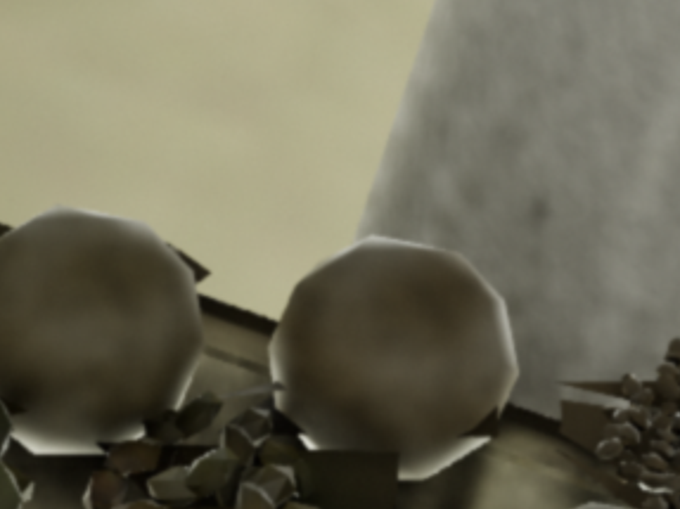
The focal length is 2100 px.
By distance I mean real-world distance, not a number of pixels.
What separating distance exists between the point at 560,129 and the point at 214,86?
3.469ft

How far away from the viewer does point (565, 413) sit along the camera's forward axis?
30.9 centimetres

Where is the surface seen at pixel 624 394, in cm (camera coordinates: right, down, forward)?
(4.3, 2.1, 31.6)

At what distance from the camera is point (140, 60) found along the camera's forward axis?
1502 mm

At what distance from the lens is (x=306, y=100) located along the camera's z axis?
1512 millimetres

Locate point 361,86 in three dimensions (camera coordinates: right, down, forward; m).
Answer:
(0.015, -0.122, 1.532)

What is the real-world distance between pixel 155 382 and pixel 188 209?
3.742 feet

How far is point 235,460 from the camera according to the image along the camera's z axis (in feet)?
0.849

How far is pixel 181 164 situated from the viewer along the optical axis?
1.448m

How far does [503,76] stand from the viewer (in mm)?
470

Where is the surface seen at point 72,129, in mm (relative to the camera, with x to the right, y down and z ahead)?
(-185, -87, 1447)

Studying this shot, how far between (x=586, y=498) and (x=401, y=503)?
0.029m

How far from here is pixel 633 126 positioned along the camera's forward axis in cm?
44.0

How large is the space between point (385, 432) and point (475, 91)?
20.4 centimetres

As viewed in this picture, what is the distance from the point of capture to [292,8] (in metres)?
1.569

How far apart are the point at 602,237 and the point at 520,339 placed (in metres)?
0.046

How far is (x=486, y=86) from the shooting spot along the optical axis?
47.7 cm
